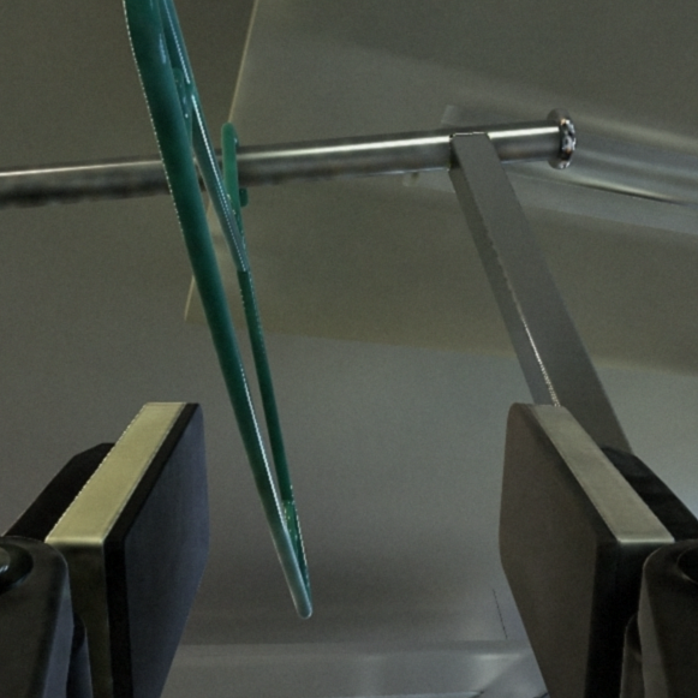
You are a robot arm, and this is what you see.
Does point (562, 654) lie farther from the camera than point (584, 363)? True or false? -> False
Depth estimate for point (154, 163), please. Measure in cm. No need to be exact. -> Roughly 47 cm from the viewpoint.
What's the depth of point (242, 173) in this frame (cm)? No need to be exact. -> 47 cm.
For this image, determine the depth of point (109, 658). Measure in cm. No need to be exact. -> 7 cm or so.
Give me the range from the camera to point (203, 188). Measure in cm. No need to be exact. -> Looks like 48 cm.
